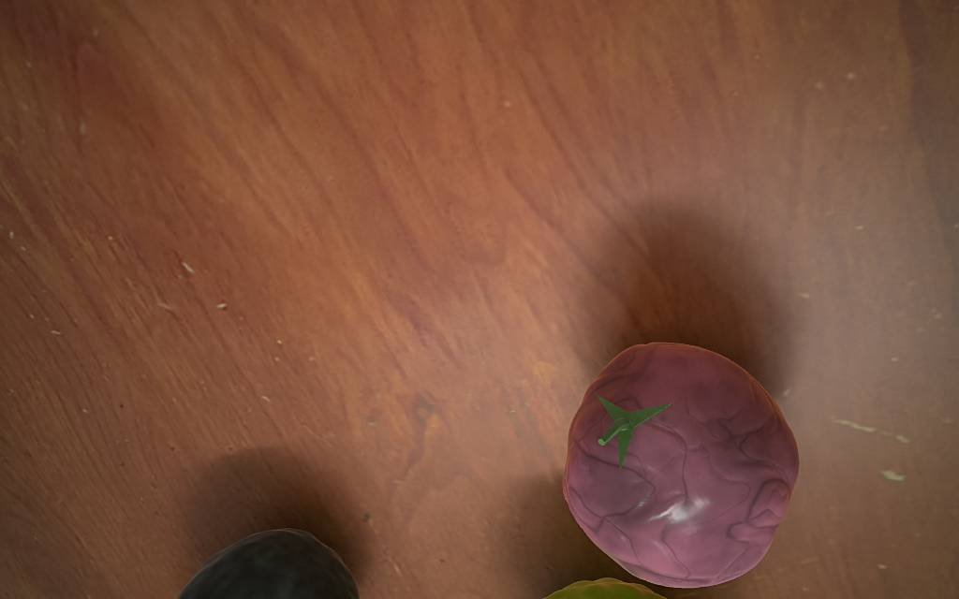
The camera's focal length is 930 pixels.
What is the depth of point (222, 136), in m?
0.24
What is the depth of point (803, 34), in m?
0.20
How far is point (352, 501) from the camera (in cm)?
29.7
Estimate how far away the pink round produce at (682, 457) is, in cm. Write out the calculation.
Physical span ≈ 5.3 cm
Edge pixels: (628, 571), (730, 360)
Apparent span = √((730 - 628)² + (571 - 360)²) = 234 px
Distance from the camera = focal length · physical span / apparent span = 930 · 5.3 / 234 = 21.1 cm
